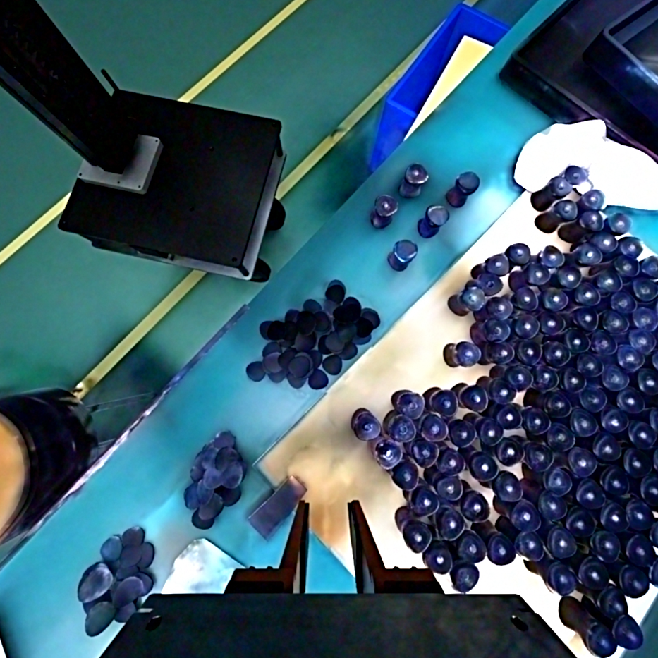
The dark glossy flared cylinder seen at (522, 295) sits 8.3 in from the camera.
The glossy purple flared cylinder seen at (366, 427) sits 7.3 in from the camera.
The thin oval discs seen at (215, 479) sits 7.1 in from the camera.
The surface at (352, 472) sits 7.7 in from the camera.
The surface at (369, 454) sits 7.9 in from the camera.
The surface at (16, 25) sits 15.4 in from the camera.
